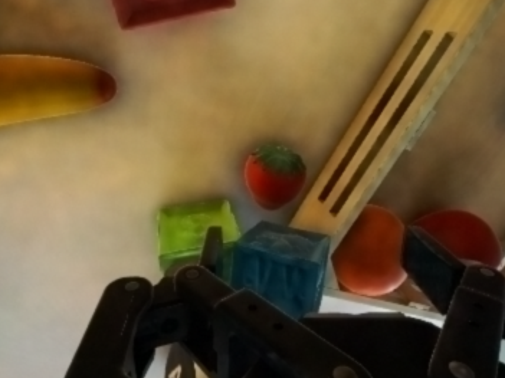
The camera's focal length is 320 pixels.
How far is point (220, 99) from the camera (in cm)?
22.7
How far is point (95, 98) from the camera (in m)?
0.18
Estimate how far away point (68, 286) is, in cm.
25.8
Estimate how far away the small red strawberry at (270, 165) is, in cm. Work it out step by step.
True size ≈ 4.5 cm
Opposite edges: (261, 146), (289, 202)
Size in pixels = √((289 − 261)² + (202 − 146)²) = 63 px
Distance from the camera = focal length × true size / size in pixels = 320 × 4.5 / 63 = 22.9 cm
